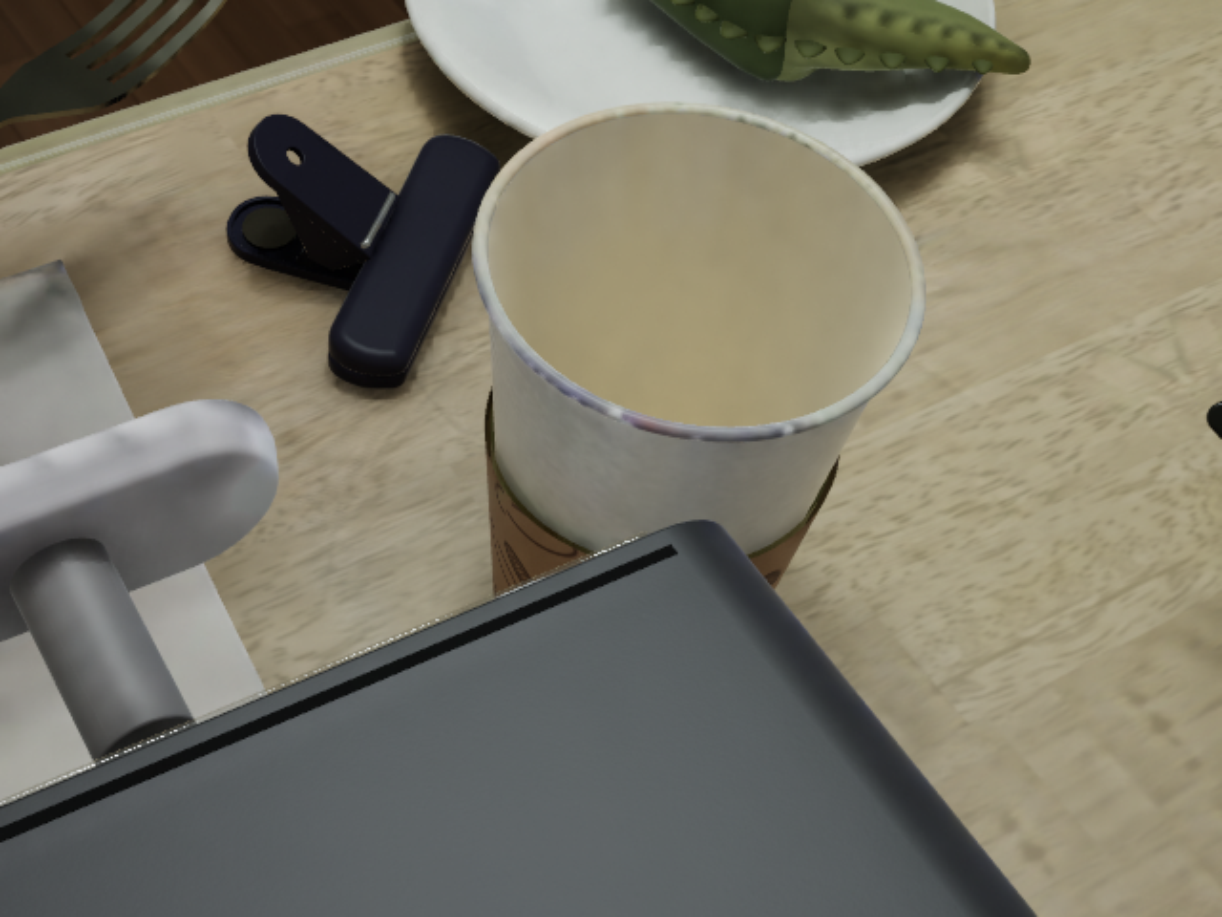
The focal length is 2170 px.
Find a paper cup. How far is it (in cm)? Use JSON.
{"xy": [663, 321], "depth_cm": 48.1}
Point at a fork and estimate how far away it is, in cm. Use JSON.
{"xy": [44, 79], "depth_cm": 51.8}
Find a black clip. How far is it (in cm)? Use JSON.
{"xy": [384, 327], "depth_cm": 53.8}
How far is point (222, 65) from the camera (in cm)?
203.3
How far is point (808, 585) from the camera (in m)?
0.508
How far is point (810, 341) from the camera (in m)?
0.462
